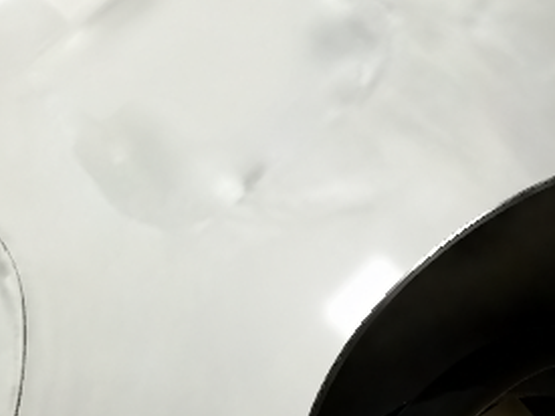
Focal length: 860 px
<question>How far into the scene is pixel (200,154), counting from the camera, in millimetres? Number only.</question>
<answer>511</answer>
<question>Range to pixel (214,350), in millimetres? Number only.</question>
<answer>458</answer>
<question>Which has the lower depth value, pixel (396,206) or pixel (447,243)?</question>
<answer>pixel (447,243)</answer>
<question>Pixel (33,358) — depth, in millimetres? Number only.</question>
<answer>480</answer>
